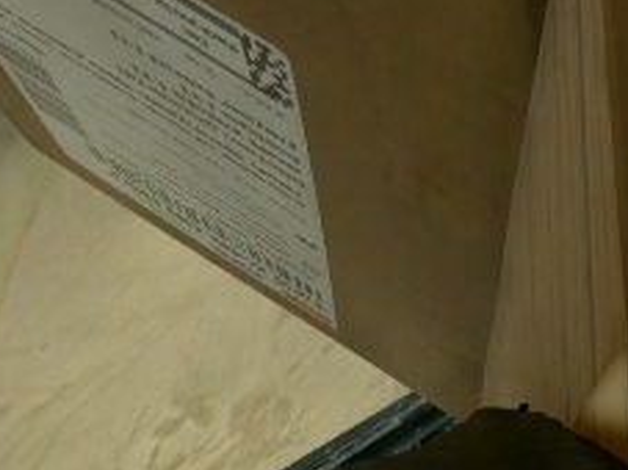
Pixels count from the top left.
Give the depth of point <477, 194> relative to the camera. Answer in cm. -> 11.2 cm
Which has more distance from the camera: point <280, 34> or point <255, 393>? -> point <255, 393>
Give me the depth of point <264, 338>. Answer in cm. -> 45.7 cm
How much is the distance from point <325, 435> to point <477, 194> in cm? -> 48.2 cm
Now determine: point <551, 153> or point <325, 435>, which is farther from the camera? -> point <325, 435>
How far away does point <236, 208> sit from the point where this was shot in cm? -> 19.2 cm
